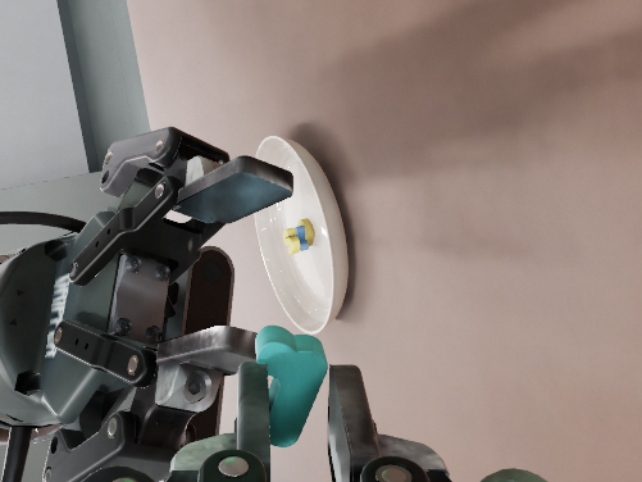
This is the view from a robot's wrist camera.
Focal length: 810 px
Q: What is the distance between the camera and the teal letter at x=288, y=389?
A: around 0.19 m
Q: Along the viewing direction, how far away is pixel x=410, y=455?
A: around 0.16 m
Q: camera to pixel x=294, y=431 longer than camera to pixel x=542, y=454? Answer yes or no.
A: no
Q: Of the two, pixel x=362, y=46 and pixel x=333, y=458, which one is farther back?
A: pixel x=362, y=46
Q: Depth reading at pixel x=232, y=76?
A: around 0.94 m
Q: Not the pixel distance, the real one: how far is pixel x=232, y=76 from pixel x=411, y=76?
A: around 0.41 m
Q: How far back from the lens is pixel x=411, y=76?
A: around 0.58 m
